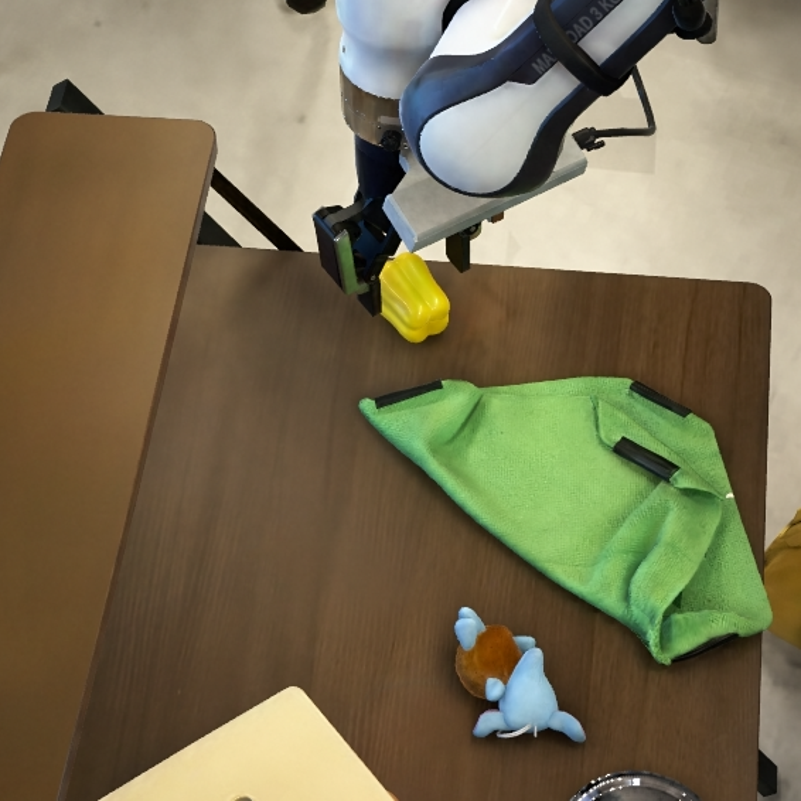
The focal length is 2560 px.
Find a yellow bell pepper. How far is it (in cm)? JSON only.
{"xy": [399, 278], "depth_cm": 181.9}
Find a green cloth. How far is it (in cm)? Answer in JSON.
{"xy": [646, 514], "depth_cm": 170.2}
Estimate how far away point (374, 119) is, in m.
1.646
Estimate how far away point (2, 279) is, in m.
1.717
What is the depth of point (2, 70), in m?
3.096
